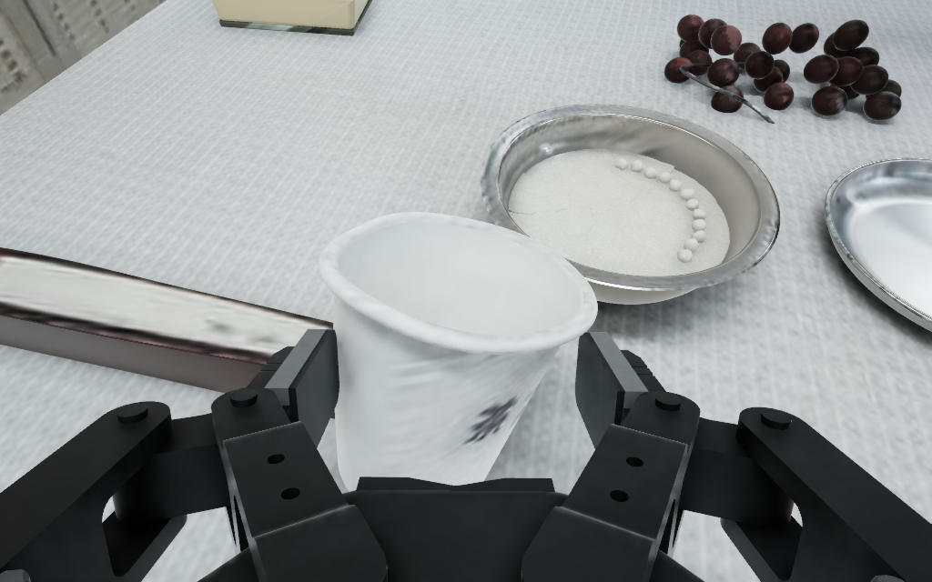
How close are the fingertips to the steel bowl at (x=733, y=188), distance-wise? (in cm) Number only. 19.3
Measure the sideways offset of the dark red grapes at (x=757, y=59) from the jaws. (in cm) Number only. Use signs: + is left. -19.6
What forward advance puts the fingertips level with the dark red grapes at (x=757, y=59)? (in cm) Number only. 25.3
